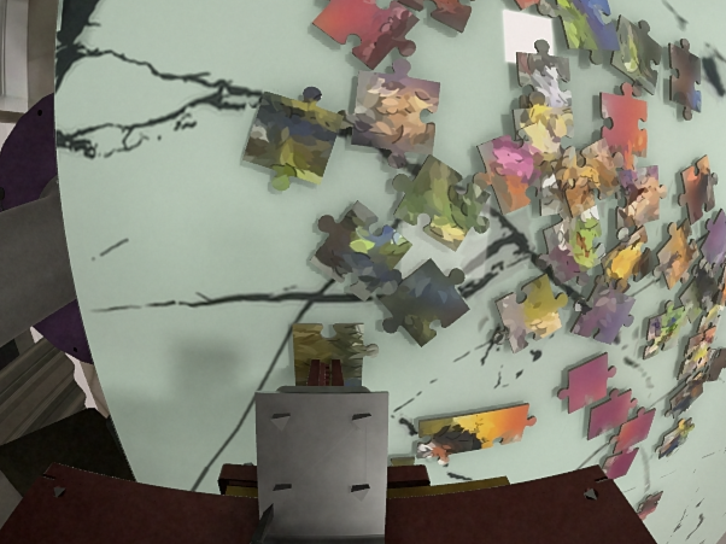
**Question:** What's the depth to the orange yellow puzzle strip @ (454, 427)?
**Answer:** About 19.6 centimetres from the camera.

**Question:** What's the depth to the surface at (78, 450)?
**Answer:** It's roughly 43.6 centimetres from the lens.

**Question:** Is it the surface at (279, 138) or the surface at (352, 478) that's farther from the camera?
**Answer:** The surface at (279, 138) lies farther out.

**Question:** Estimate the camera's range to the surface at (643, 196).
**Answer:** I'd say 16.5 centimetres.

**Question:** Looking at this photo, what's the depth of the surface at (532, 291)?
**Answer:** I'd say 17.5 centimetres.

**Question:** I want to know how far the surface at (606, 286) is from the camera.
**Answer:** Somewhere near 17.6 centimetres.

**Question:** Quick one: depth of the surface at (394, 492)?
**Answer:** 9.4 centimetres or so.

